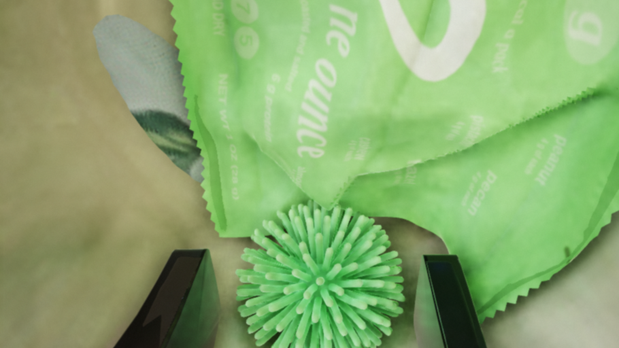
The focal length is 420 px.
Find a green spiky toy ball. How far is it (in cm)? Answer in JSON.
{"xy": [293, 283], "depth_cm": 8.9}
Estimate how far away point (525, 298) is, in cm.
9.5
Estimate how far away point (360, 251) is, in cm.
8.6
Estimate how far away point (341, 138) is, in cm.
7.6
